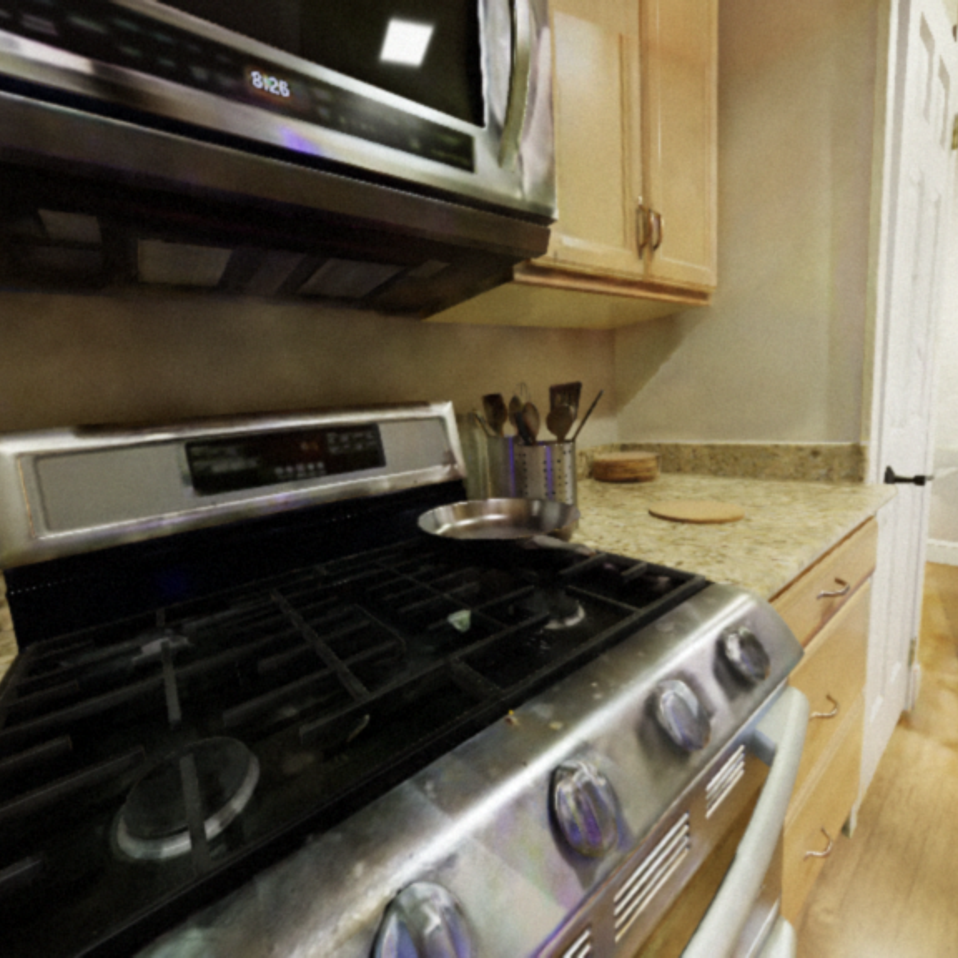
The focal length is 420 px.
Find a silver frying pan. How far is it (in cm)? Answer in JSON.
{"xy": [494, 524], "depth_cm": 82.1}
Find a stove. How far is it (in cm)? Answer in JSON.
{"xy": [190, 890], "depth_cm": 21.4}
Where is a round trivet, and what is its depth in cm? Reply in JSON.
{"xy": [686, 508], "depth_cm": 87.4}
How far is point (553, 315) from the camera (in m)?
1.072
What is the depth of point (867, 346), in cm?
91.7
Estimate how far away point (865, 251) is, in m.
0.915
